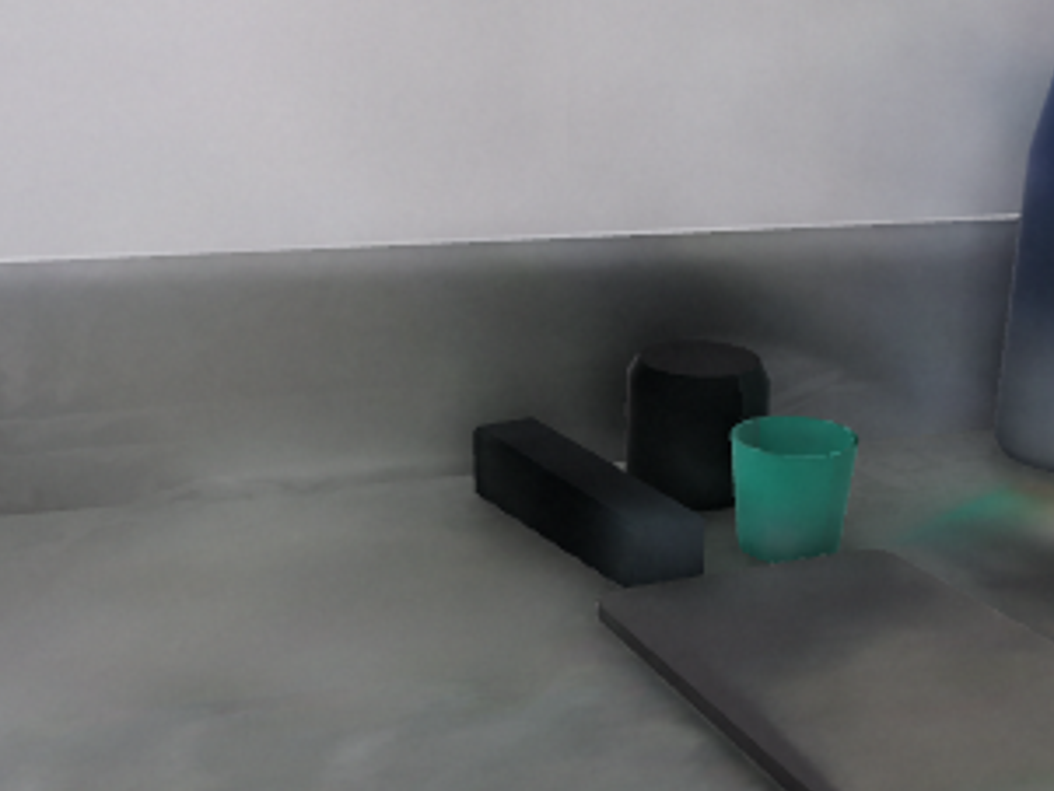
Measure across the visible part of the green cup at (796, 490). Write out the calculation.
Physical size ~ 4.7 cm
Edge pixels: (736, 490), (850, 490)
Apparent size = 850 - 736 = 114 px
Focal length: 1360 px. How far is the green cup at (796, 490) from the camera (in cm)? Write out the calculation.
Depth = focal length * physical size / apparent size = 1360 * 4.7 / 114 = 56.1 cm
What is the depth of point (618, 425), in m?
0.68
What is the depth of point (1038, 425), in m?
0.67
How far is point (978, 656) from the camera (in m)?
0.49
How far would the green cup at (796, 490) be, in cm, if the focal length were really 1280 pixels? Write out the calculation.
Depth = focal length * physical size / apparent size = 1280 * 4.7 / 114 = 52.8 cm
